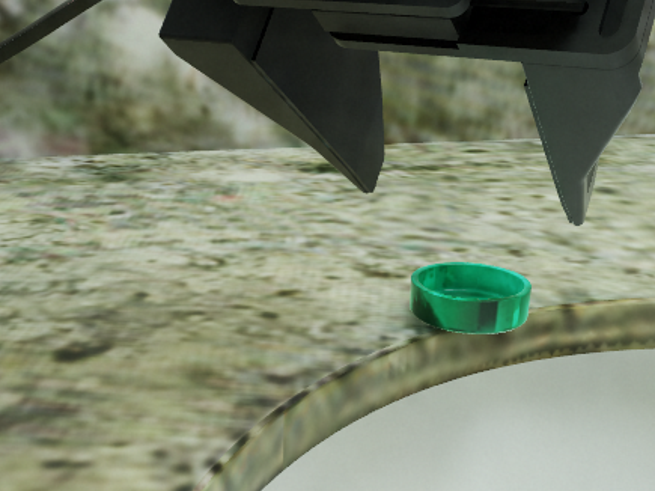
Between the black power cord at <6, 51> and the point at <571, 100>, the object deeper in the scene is the black power cord at <6, 51>.
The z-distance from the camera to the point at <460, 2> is 0.192 metres.
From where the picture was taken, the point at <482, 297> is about 0.317 metres away.
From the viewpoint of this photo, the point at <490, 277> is 0.319 metres away.
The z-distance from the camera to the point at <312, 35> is 0.257 metres.
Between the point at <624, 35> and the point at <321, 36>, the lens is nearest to the point at <624, 35>.
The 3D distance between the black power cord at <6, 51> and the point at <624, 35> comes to 0.282 metres.
